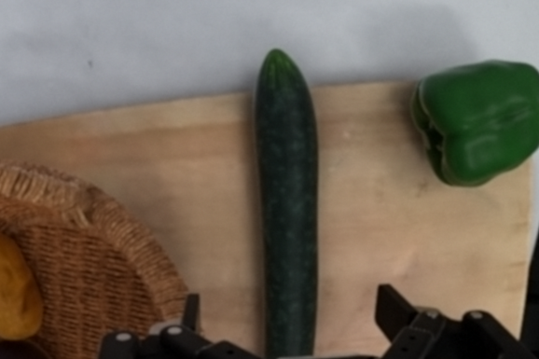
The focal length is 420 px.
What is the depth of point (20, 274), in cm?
28.7
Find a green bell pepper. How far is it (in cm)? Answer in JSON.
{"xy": [488, 141], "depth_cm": 19.7}
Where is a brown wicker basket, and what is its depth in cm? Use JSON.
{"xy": [69, 199], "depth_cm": 20.2}
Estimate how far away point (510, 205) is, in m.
0.267
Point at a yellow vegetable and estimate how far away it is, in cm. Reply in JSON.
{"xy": [10, 302], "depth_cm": 27.5}
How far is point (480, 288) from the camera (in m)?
0.278
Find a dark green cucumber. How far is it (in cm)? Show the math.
Pixel: (283, 272)
Endpoints: (259, 206), (317, 203)
Size in pixels = sqrt((317 - 259)^2 + (206 - 203)^2) = 58 px
Physical size ≈ 3.7 cm
Depth = focal length * physical size / size in pixels = 420 * 3.7 / 58 = 26.8 cm
